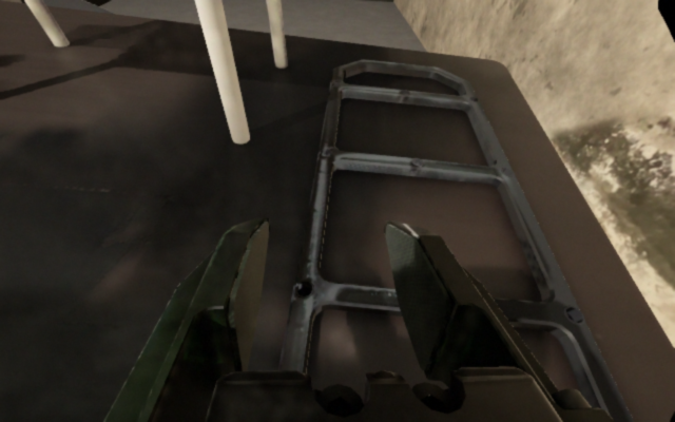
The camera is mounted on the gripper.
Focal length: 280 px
the white shelf rack at <231, 85> camera distance (millimetres): 219
the point at <473, 113> camera distance (millimetres): 310
the point at <492, 301> camera distance (millimetres): 68
